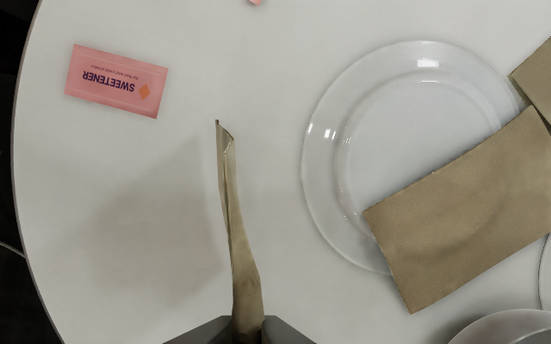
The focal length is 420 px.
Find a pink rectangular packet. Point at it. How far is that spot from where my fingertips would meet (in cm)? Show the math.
Where the fingertips would meet: at (252, 326), depth: about 12.8 cm
Pink rectangular packet: at (107, 79), depth: about 28.3 cm
Forward = object depth - fingertip depth = 28.3 - 12.8 = 15.5 cm
Right of the fingertips: about -10.8 cm
Down from the fingertips: about -11.1 cm
Distance = sqrt(forward^2 + right^2 + down^2) = sqrt(15.5^2 + (-10.8)^2 + (-11.1)^2) = 21.9 cm
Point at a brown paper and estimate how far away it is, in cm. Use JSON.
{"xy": [250, 290], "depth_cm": 12.0}
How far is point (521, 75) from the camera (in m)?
0.329
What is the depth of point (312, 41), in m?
0.304
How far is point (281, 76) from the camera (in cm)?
30.4
